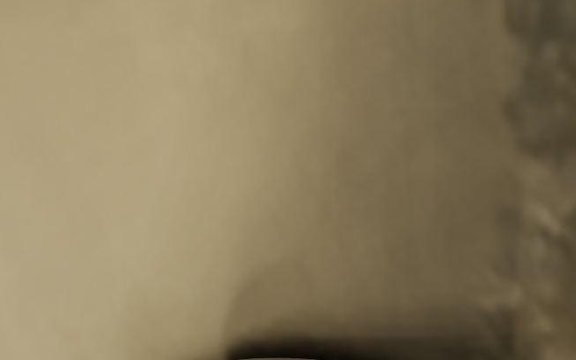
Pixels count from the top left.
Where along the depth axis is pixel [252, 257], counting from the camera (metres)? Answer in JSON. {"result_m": 0.102}
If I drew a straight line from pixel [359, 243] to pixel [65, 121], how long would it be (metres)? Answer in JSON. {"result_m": 0.031}
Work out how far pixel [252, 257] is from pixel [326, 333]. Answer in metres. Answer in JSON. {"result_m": 0.011}
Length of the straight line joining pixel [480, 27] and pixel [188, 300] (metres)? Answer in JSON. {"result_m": 0.039}
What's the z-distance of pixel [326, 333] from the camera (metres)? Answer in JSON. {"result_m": 0.103}
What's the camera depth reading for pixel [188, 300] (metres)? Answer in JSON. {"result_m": 0.102}
